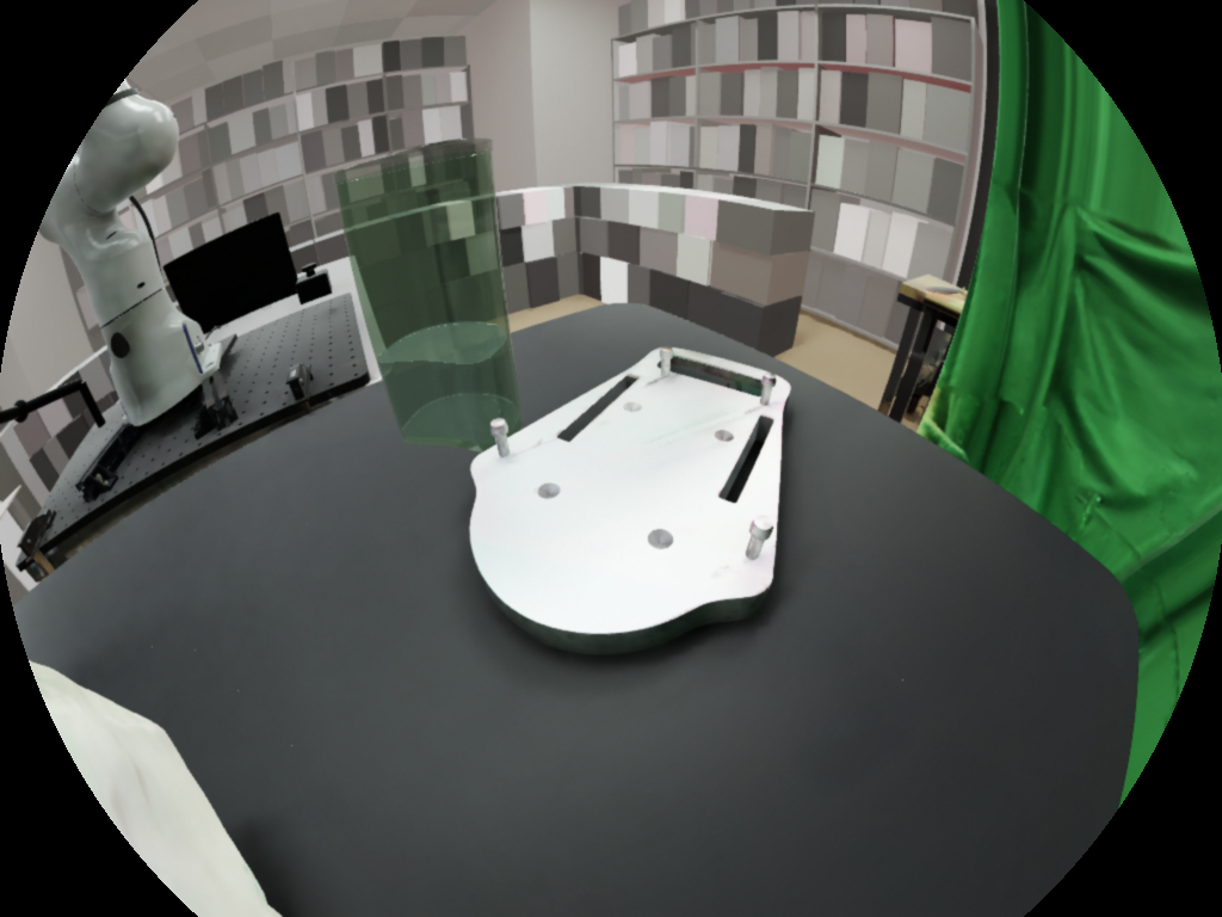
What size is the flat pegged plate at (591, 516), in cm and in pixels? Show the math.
Physical size ≈ 17.4 cm
Edge pixels: (475, 486), (777, 514)
Apparent size = sqrt((777 - 475)^2 + (514 - 486)^2) = 303 px
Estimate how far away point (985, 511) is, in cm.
23.9
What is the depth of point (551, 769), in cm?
14.2
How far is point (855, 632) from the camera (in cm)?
18.4
